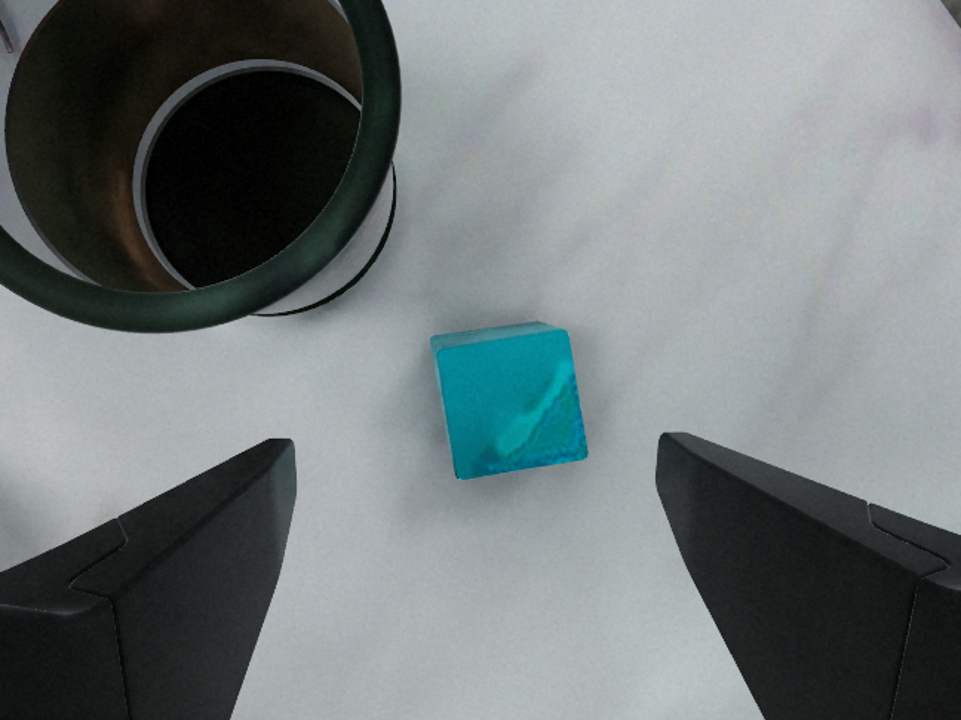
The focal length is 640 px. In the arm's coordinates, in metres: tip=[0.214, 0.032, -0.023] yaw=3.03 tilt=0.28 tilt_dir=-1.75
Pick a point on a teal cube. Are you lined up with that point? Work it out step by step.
Teal cube: pixel (493, 393)
Where the gripper would land: (453, 409)
Gap right in the picture ≈ 0.012 m
Gap up in the picture ≈ 0.004 m
Picture right, in the arm's axes = (cos(yaw), sin(yaw)) = (cos(3.03), sin(3.03)) = (-0.994, 0.111)
Picture up, in the arm's axes = (-sin(yaw), cos(yaw)) = (-0.111, -0.994)
Move = gap right × picture right + gap up × picture up = 0.012 × (-0.994, 0.111) + 0.004 × (-0.111, -0.994) = (-0.012, -0.003) m
Target = tip + move = (0.214, 0.032) + (-0.012, -0.003) = (0.202, 0.029) m
Distance to move = √((-0.012)² + (-0.003)²) = 0.012 m
Lined up (within 0.02 m)? 0.012 < 0.02, so yes
